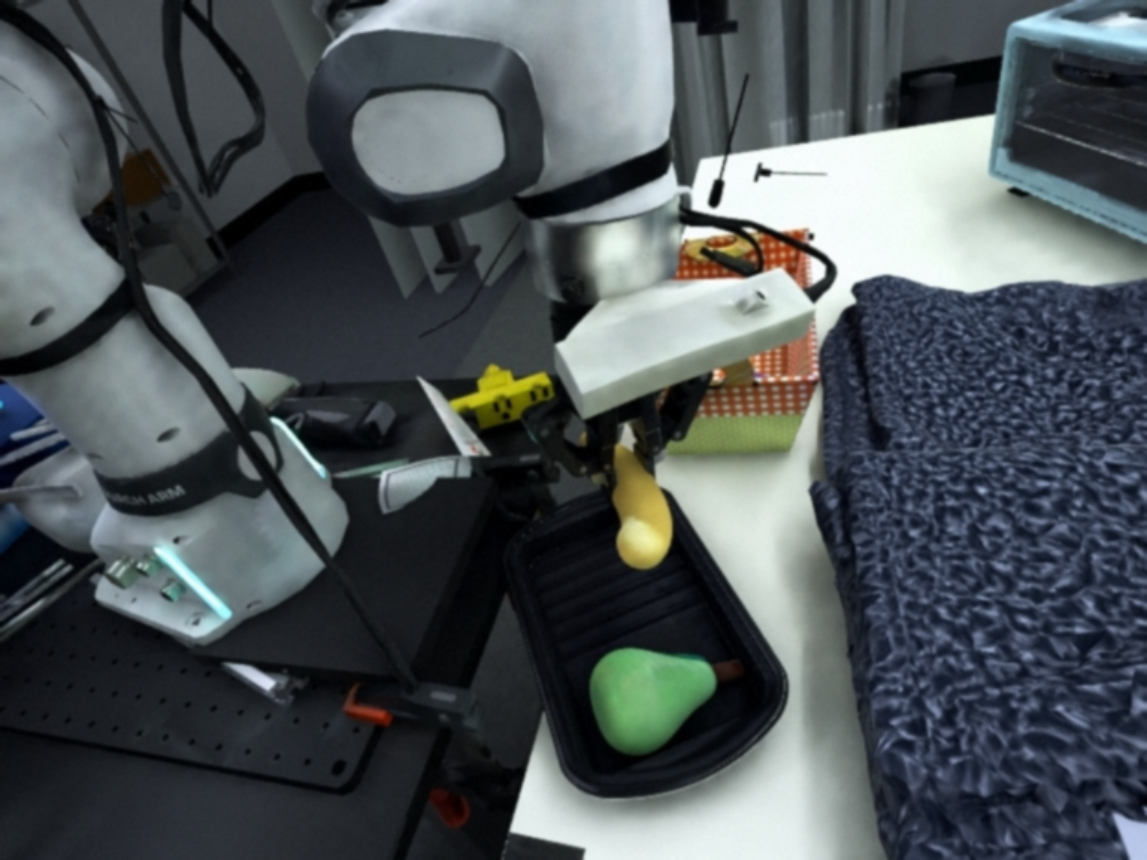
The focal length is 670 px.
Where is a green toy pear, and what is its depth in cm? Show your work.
Location: (674, 683)
Edge pixels: (627, 649), (686, 717)
Apparent span = sqrt((686 - 627)^2 + (717 - 649)^2) = 90 px
Actual span: about 5.4 cm
Distance from the camera = focal length * actual span / apparent span = 670 * 5.4 / 90 = 40.2 cm
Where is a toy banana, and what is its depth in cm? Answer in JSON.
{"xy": [647, 551], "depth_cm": 42.3}
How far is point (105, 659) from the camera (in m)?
0.568
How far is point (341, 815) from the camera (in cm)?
43.3
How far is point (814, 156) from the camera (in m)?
1.107
